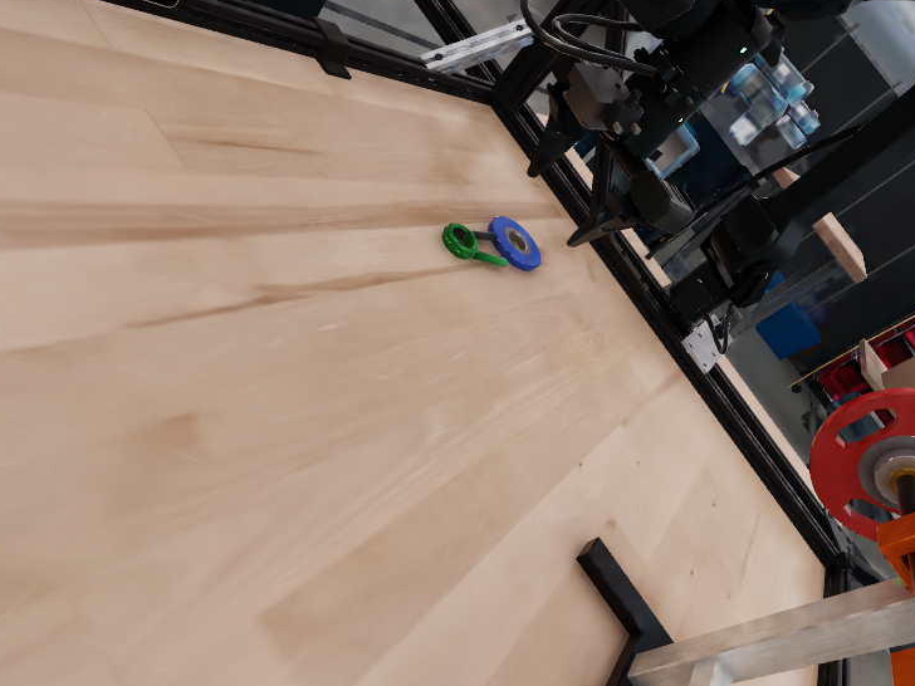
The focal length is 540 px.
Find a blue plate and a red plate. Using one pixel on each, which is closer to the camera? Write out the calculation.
Blue plate: pixel (531, 253), depth ≈ 54.6 cm
Red plate: pixel (837, 473), depth ≈ 32.1 cm
Compare the depths: 32.1 < 54.6
Closer: red plate
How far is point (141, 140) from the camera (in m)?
0.307
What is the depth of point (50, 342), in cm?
22.4
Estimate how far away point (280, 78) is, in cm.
42.8
